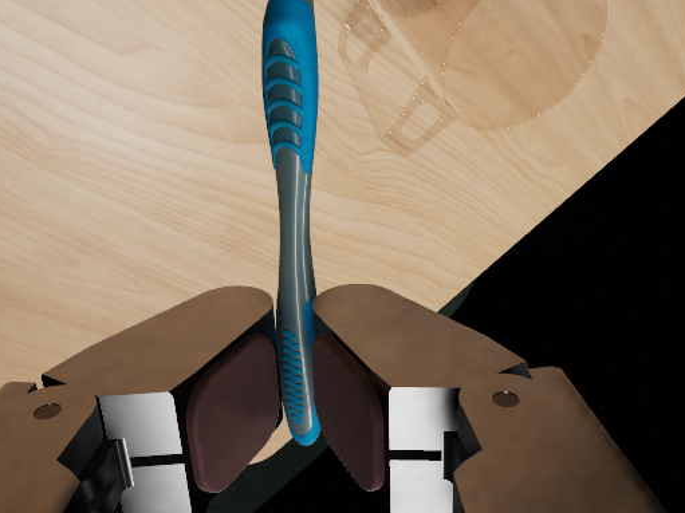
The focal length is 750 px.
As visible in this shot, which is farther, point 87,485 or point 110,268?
point 110,268

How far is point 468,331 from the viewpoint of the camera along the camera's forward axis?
16.3 cm

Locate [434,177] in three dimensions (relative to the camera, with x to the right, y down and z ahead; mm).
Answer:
(60, -51, 484)

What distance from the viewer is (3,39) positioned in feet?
1.057

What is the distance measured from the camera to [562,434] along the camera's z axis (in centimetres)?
12.8

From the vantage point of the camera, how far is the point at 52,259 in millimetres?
413

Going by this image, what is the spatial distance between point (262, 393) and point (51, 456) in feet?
0.180

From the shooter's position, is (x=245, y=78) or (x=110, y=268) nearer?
(x=245, y=78)

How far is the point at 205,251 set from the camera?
1.485 feet

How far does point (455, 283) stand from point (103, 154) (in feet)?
0.965

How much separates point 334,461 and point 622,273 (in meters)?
0.947

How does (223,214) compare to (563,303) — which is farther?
(563,303)

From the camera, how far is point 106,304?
0.452 m

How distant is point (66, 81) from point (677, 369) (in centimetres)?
131.4

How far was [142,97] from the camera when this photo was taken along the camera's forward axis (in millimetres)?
366

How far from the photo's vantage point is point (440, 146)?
0.466 meters

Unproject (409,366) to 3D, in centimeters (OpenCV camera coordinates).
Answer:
(1.4, 2.2, 15.2)
